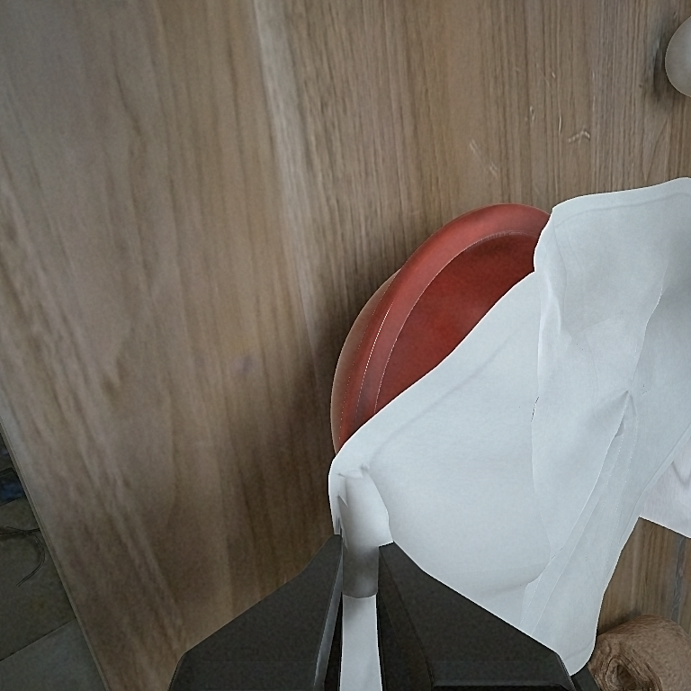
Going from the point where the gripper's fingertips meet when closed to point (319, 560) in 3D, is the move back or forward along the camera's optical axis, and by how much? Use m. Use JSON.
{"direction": "back", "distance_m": 0.028}

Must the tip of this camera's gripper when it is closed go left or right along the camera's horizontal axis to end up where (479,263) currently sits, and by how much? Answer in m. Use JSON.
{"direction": "right", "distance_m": 0.056}

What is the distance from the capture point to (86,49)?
0.167 metres

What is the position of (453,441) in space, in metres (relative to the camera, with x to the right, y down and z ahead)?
(0.028, 0.025, 0.153)

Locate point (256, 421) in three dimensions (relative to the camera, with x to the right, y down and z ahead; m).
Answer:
(-0.035, 0.030, 0.232)

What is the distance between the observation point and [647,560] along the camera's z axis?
52.5 cm

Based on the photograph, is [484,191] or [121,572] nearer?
[121,572]

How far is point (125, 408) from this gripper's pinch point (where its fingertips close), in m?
0.094

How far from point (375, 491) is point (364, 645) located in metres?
0.057

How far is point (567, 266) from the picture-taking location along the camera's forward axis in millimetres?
197

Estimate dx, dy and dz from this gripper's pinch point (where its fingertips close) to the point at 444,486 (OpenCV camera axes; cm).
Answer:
(2.2, -1.8, 0.0)

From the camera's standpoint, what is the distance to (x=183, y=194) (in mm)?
194

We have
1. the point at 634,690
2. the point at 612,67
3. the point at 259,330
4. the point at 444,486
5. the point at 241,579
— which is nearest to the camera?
the point at 444,486

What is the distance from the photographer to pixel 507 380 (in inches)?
5.91

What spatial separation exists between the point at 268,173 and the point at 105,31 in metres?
0.065

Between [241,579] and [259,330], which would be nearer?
[259,330]

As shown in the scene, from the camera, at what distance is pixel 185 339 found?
20.6 centimetres

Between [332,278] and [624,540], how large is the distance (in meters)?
0.169

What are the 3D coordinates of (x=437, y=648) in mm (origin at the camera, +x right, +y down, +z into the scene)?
(13, 43, 84)

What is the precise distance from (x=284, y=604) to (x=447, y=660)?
3.2 cm

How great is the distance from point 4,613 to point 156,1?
1.189m

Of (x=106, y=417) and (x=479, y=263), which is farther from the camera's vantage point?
(x=479, y=263)

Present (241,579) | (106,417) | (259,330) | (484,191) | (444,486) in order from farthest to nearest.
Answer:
(484,191), (241,579), (259,330), (106,417), (444,486)

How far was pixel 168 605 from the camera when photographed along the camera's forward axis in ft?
0.745

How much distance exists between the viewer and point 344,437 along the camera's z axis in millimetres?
189

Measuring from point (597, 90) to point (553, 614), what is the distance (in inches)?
10.35

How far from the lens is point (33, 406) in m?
0.180
